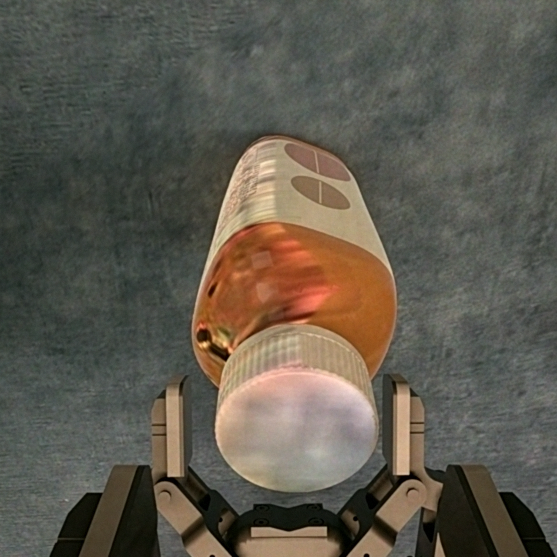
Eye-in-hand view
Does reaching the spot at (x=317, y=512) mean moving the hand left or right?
Right.
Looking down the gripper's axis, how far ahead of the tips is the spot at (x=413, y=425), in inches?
Approx. 3.3 inches.
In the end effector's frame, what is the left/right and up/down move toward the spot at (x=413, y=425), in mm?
Right 51 millimeters, down 58 millimeters.
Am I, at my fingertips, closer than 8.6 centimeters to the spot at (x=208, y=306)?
Yes.
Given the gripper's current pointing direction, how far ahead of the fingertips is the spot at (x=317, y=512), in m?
Approx. 0.076 meters.
